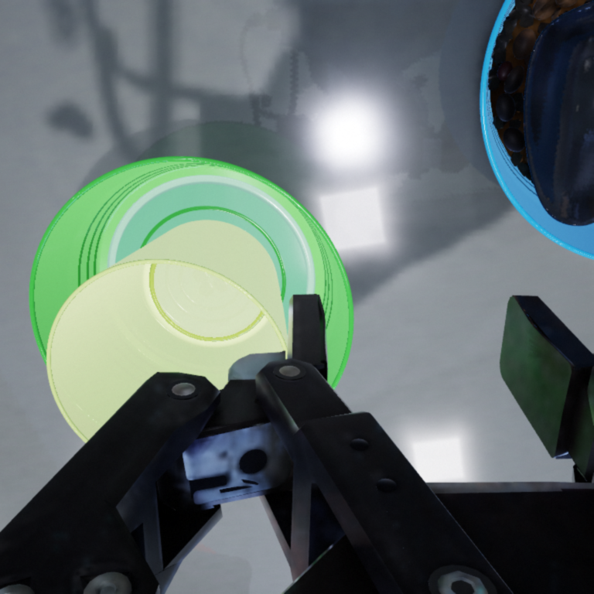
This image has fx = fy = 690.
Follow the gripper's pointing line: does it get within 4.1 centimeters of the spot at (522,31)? no
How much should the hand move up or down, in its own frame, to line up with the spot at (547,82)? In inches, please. up: 1.9 inches
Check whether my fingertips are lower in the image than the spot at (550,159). yes
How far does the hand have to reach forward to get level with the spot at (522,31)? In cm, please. 10.6 centimeters
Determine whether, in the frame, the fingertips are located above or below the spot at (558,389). above
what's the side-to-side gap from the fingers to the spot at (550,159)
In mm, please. right: 63 millimeters
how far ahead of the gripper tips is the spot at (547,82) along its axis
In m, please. 0.096 meters
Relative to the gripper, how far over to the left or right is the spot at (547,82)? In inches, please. right: 2.4 inches
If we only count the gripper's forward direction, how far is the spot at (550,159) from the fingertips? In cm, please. 8.8 centimeters
